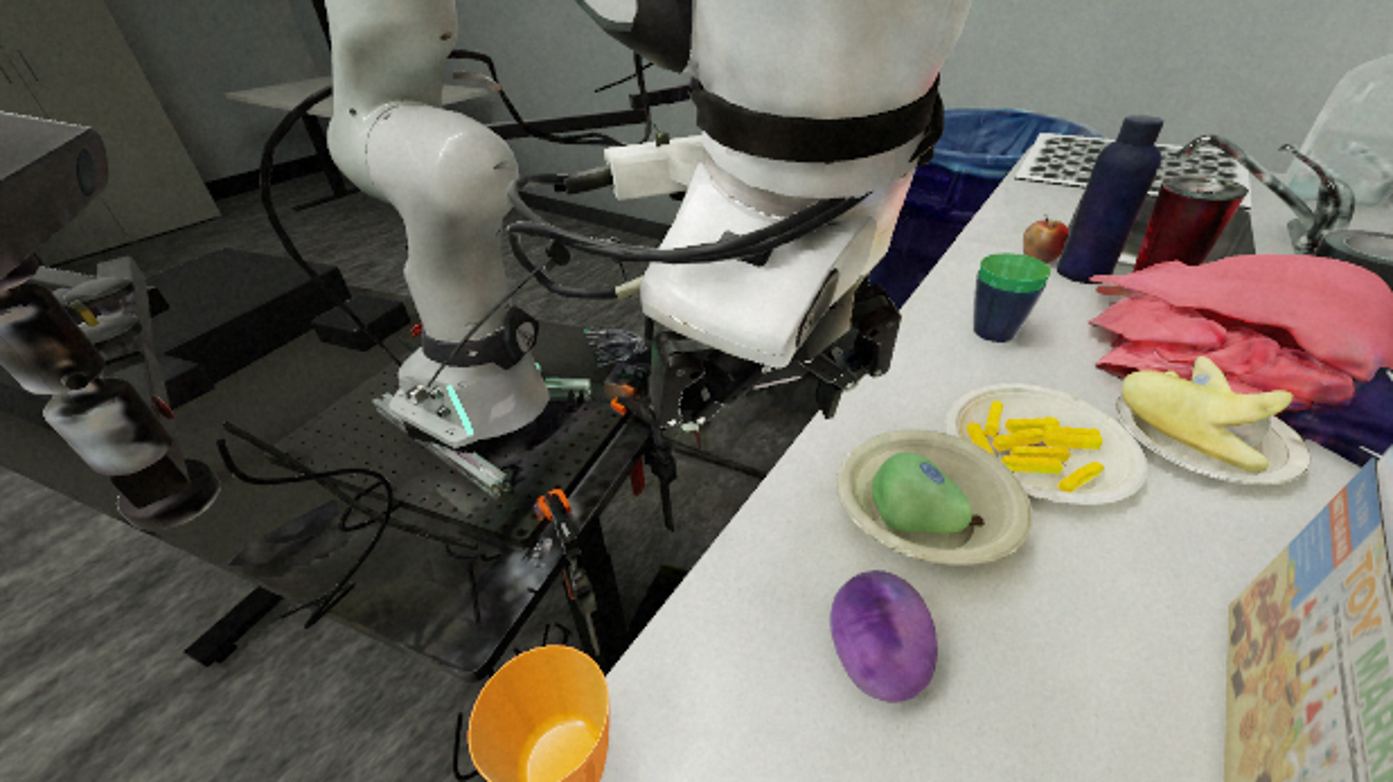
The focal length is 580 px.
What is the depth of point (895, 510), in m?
0.48
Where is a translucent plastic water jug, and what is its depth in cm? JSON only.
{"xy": [1358, 147], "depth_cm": 101.7}
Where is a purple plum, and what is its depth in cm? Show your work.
Location: (895, 638)
Edges: (836, 652), (932, 620)
Span in pixels = √((932 − 836)² + (652 − 620)²) = 101 px
Actual span ≈ 6.8 cm
Distance = focal length × actual span / span in pixels = 580 × 6.8 / 101 = 39.0 cm
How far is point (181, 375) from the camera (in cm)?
37.0
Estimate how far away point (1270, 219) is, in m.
1.02
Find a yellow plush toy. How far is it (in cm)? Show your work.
Location: (1175, 406)
Edges: (1186, 445), (1219, 367)
Span in pixels = √((1219 − 1186)² + (445 − 367)²) = 85 px
Actual span ≈ 8.2 cm
Distance = focal length × actual span / span in pixels = 580 × 8.2 / 85 = 56.0 cm
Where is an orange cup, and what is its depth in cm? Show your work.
Location: (515, 724)
Edges: (469, 730), (608, 730)
Span in pixels = 608 − 469 = 139 px
Actual span ≈ 8.0 cm
Distance = focal length × actual span / span in pixels = 580 × 8.0 / 139 = 33.4 cm
